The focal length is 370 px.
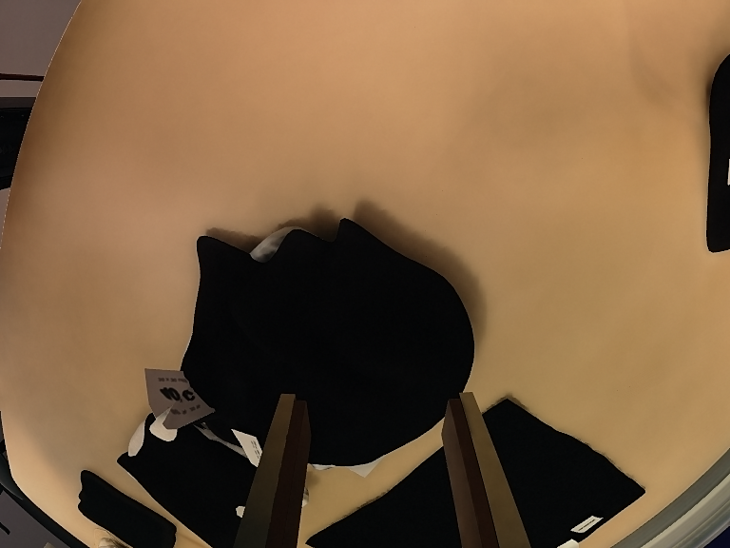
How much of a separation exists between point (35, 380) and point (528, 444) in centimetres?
55.8

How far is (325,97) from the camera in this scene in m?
0.205

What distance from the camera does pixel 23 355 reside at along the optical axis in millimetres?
303

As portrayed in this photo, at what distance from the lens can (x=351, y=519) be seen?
12.82 inches

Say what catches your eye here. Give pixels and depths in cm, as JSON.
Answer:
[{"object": "folded black towel", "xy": [124, 527], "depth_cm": 39.4}, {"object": "crumpled black towel", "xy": [295, 336], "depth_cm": 19.9}]

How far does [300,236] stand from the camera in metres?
0.209

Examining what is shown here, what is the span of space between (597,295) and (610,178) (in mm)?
86

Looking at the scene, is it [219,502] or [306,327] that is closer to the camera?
[306,327]

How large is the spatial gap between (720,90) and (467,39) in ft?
0.666

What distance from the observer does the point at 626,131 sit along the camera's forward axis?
0.638ft

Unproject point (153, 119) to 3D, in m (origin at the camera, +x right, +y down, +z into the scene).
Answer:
(-0.148, -0.108, 0.212)

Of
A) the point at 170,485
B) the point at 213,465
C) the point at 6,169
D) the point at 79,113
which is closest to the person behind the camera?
the point at 79,113

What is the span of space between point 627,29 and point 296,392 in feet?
1.110

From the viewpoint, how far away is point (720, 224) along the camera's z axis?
0.653 feet

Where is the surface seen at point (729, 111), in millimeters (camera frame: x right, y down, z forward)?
(273, -122, 158)

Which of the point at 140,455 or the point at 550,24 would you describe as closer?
the point at 550,24

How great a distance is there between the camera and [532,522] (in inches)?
12.42

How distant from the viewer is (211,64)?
0.199 metres
